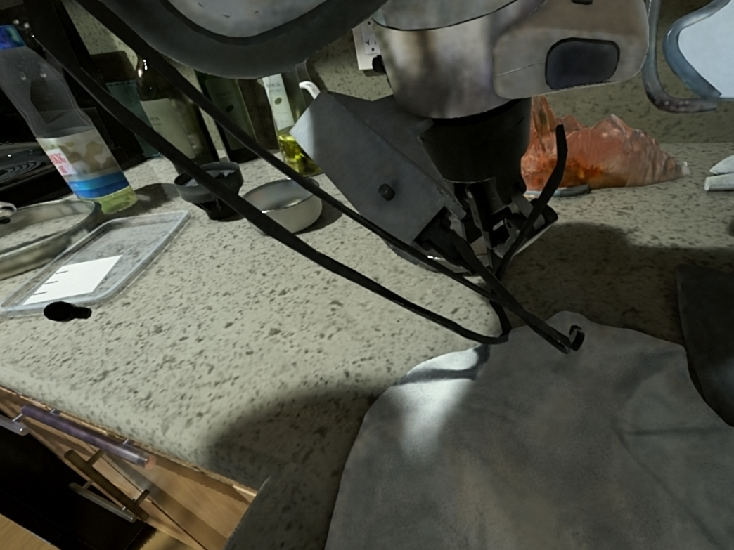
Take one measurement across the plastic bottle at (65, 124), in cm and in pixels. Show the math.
Real size ≈ 9.0 cm
Endpoints: (39, 143), (83, 112)
Apparent size = √((83 − 39)² + (143 − 112)²) = 54 px
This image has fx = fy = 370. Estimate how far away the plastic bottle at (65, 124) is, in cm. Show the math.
Distance = focal length × real size ÷ apparent size = 370 × 9.0 ÷ 54 = 61.7 cm
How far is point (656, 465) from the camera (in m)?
0.20
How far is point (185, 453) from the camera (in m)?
0.26
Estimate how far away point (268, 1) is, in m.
0.12
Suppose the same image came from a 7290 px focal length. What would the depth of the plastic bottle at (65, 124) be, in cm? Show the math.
Distance = focal length × real size ÷ apparent size = 7290 × 9.0 ÷ 54 = 1215.0 cm
